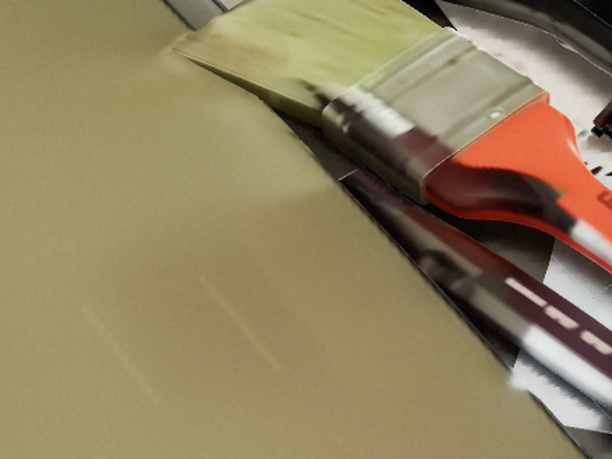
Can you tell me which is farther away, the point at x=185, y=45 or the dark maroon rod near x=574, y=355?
In terms of distance to the camera, between the point at x=185, y=45 and the dark maroon rod near x=574, y=355 the larger belongs to the point at x=185, y=45.
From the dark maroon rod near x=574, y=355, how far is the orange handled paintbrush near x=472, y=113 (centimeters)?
The orange handled paintbrush near x=472, y=113 lies at a distance from the dark maroon rod near x=574, y=355 of about 7.2 cm.
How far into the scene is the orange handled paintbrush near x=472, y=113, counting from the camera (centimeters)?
The orange handled paintbrush near x=472, y=113 is at a depth of 49.3 cm.
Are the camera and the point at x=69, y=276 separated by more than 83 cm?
No.
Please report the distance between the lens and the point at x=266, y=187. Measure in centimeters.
The distance from the camera to the point at x=266, y=187 is 48.8 cm.
